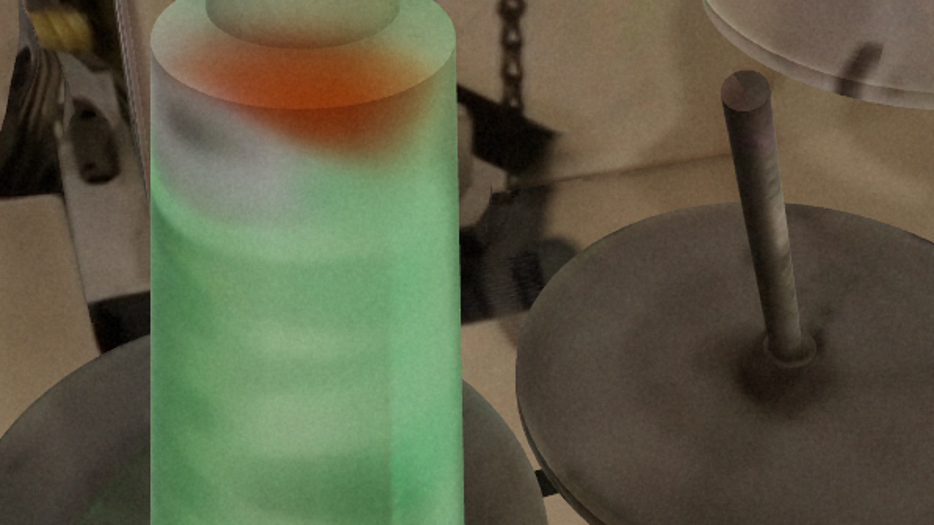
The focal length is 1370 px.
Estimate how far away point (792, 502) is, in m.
0.260
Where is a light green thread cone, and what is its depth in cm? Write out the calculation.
Pixel: (312, 259)
Edge pixels: (150, 277), (460, 277)
Size in the image = 460 − 150 = 310 px
Physical size ≈ 4.2 cm
Distance from the camera = focal length × physical size ÷ size in the image = 1370 × 4.2 ÷ 310 = 18.6 cm
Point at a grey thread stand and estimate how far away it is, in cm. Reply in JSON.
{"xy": [854, 353], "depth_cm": 28.7}
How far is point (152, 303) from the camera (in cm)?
19.2
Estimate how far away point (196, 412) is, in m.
0.188
